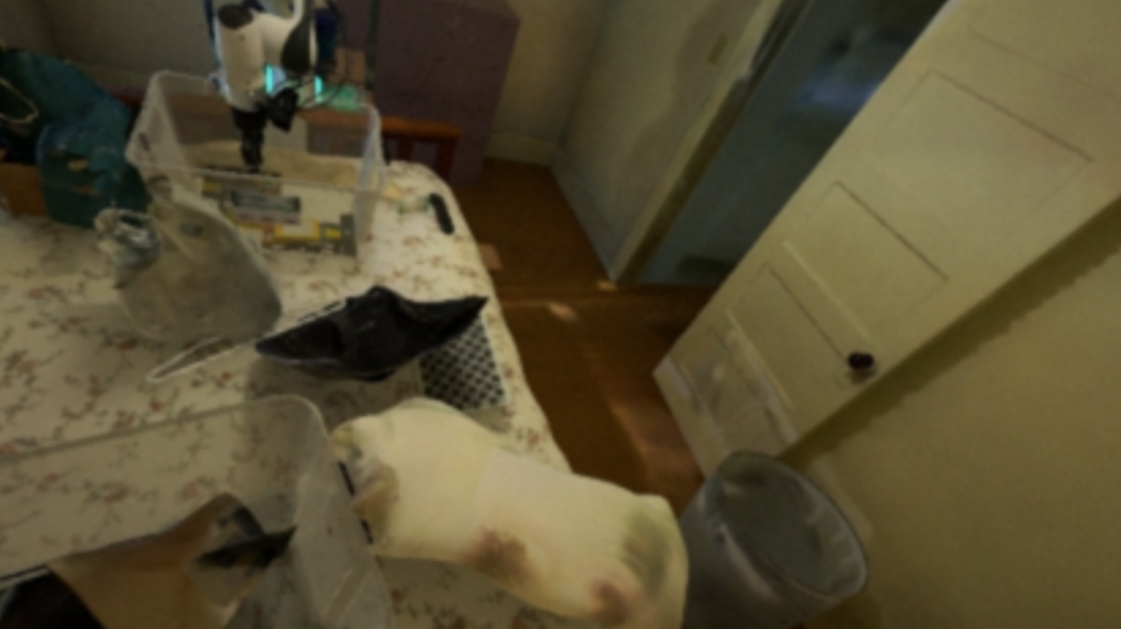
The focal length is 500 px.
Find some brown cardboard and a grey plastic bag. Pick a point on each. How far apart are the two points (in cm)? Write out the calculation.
Brown cardboard: pixel (134, 586), depth ≈ 61.3 cm
Grey plastic bag: pixel (175, 298), depth ≈ 97.0 cm
Offset in the image plane ≈ 43.4 cm
Depth offset = 97.0 − 61.3 = 35.7 cm
Straight-line distance = √(offset in the image plane² + depth offset²) = √(43.4² + 35.7²) = 56.2 cm
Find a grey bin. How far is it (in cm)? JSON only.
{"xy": [735, 565], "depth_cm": 148.4}
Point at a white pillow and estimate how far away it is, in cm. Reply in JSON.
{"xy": [496, 510], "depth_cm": 76.4}
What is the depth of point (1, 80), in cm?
99.7
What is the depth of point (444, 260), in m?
1.457
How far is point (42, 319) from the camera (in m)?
1.017
